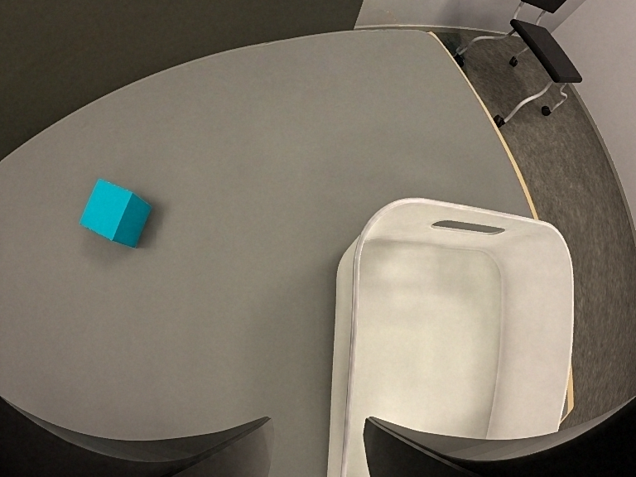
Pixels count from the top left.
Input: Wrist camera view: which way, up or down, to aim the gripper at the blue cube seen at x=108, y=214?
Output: Up from the camera's view.
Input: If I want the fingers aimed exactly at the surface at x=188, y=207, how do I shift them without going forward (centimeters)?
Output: Go 11.2cm left and 5.9cm up.
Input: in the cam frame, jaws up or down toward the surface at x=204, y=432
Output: Direction: down.
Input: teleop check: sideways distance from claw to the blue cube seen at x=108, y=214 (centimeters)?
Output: Probably 16.0cm left.
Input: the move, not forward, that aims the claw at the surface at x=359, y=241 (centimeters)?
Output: Slide 2.1cm right and 5.1cm up.
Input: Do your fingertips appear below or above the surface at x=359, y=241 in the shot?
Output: In the shot, the fingertips are below the surface at x=359, y=241.
